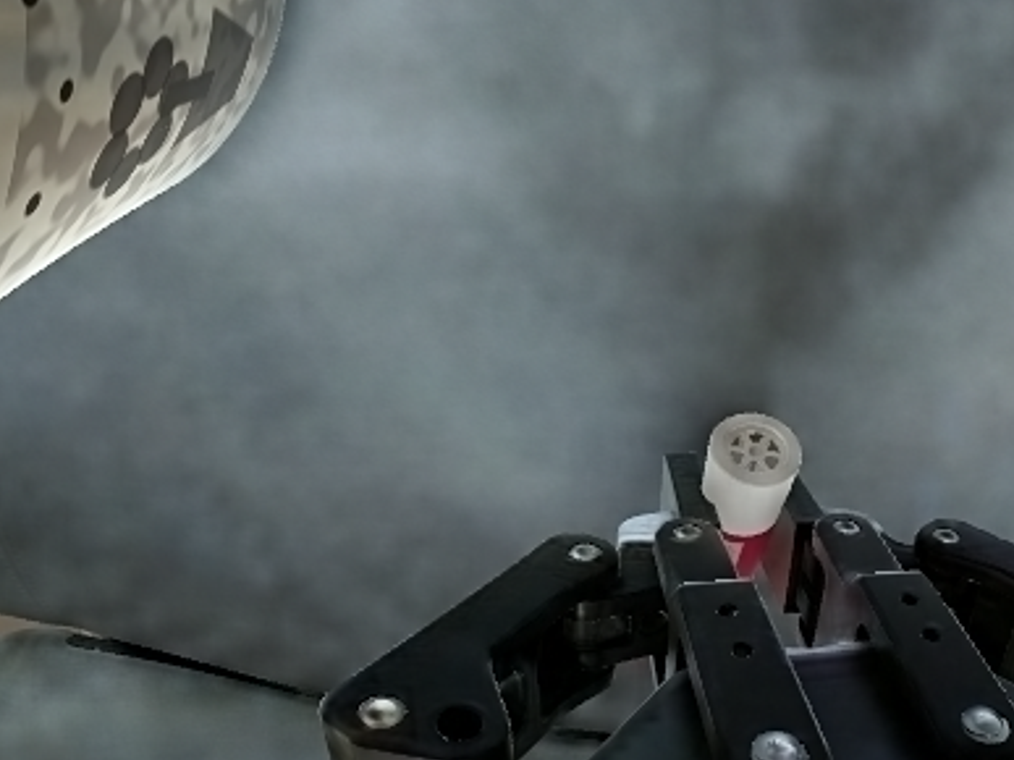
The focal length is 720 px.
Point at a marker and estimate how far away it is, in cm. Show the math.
Location: (755, 496)
Edge pixels: (705, 476), (780, 508)
Span in the image = √((780 - 705)² + (508 - 476)²) = 82 px
Real span ≈ 1.6 cm
Depth = focal length · real span / span in the image = 720 · 1.6 / 82 = 14.0 cm
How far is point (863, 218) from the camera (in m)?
0.15
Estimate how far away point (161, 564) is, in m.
0.20
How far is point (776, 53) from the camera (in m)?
0.14
